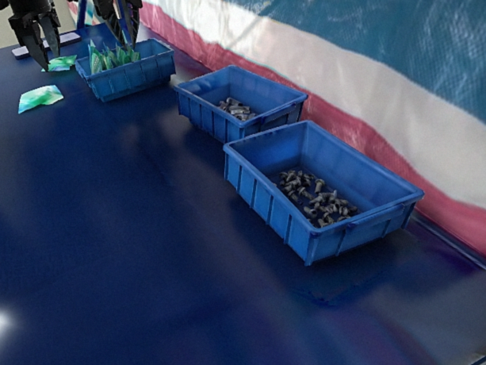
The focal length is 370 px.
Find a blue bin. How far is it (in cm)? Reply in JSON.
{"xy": [158, 67], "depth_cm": 60.2}
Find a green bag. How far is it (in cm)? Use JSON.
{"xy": [57, 64], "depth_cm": 72.5}
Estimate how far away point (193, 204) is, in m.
0.382
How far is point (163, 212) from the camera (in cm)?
37.9
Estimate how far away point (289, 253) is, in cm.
31.6
